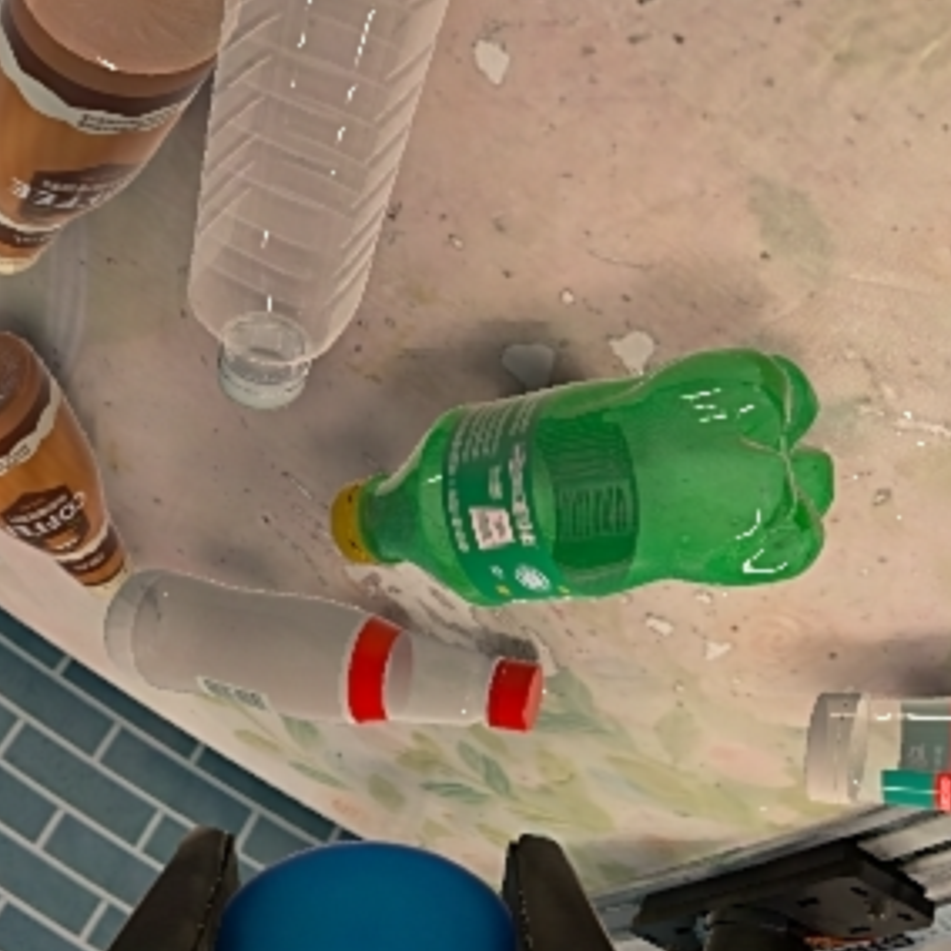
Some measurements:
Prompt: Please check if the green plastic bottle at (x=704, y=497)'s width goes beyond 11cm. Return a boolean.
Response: False

